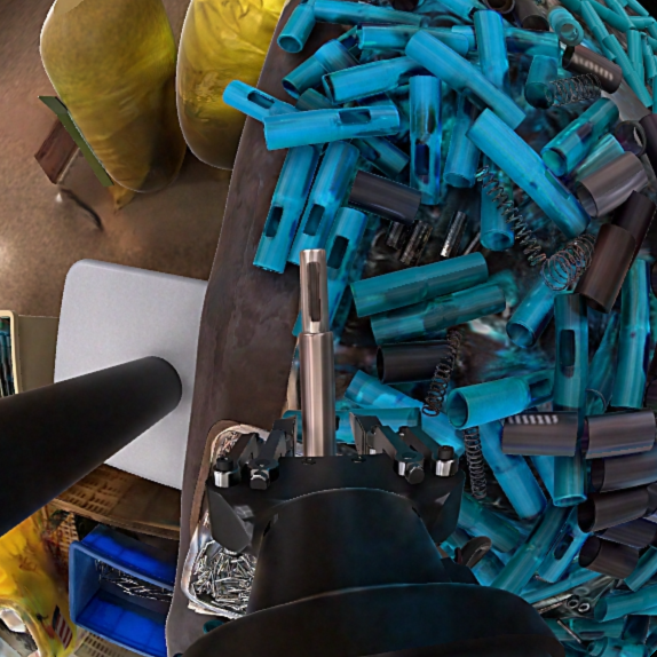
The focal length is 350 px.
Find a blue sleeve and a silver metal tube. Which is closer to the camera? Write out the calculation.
Blue sleeve: pixel (301, 179), depth ≈ 29.0 cm
Silver metal tube: pixel (323, 440), depth ≈ 19.9 cm
Compare the depths: 19.9 < 29.0
Closer: silver metal tube
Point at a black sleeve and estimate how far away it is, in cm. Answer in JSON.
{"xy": [602, 507], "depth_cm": 15.4}
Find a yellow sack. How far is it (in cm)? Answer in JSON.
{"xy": [129, 124], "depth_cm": 65.5}
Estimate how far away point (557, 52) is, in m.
0.205
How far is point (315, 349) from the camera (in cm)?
20.1
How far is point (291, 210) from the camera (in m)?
0.291
